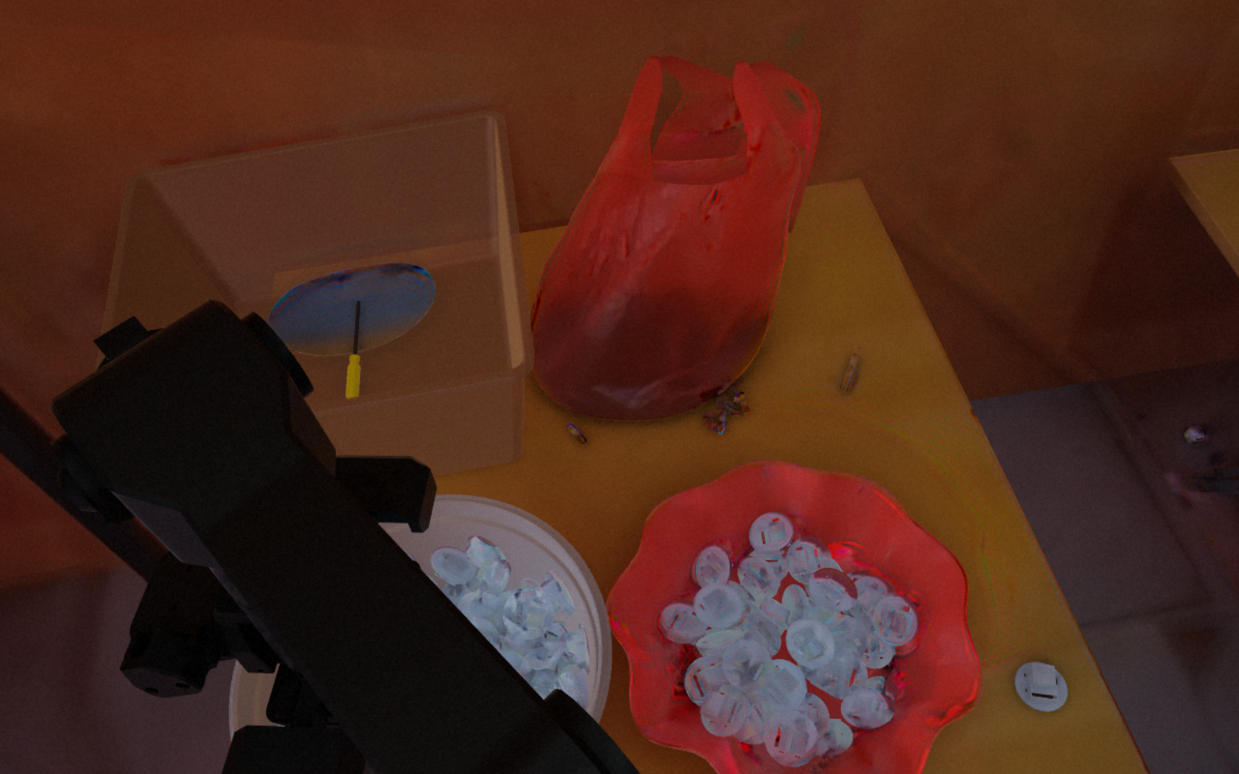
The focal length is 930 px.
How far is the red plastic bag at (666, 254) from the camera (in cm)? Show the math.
Real span: about 28.2 cm
Edge pixels: (623, 420), (715, 71)
Span in pixels = sqrt((715 - 623)^2 + (420 - 71)^2) = 361 px
Distance from the camera = focal length * real span / span in pixels = 930 * 28.2 / 361 = 72.6 cm
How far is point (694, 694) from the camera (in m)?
0.624
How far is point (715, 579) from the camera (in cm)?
66.0
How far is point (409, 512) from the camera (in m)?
0.476
